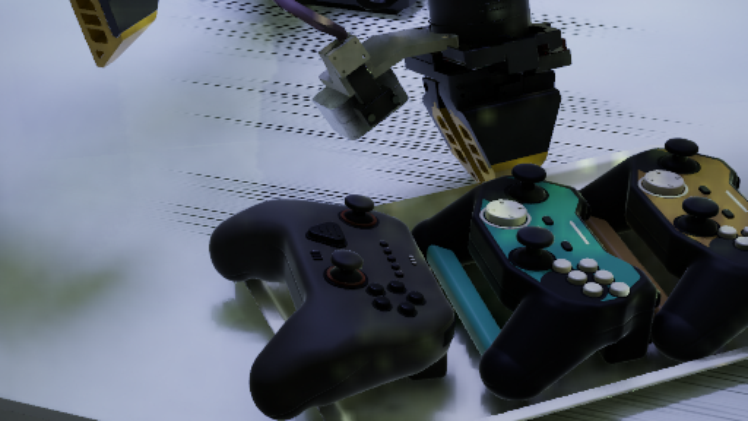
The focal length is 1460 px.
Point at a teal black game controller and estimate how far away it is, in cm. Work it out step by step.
Pixel: (557, 259)
Edges: (460, 318), (605, 248)
Size in pixels = sqrt((605 - 460)^2 + (318 - 248)^2) = 161 px
Real size ≈ 8.0 cm
Depth = focal length * real size / size in pixels = 1460 * 8.0 / 161 = 72.5 cm
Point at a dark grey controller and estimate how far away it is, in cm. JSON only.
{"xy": [367, 275], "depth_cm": 70.2}
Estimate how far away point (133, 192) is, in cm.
89.9
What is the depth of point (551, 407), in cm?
66.9
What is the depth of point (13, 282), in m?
0.810
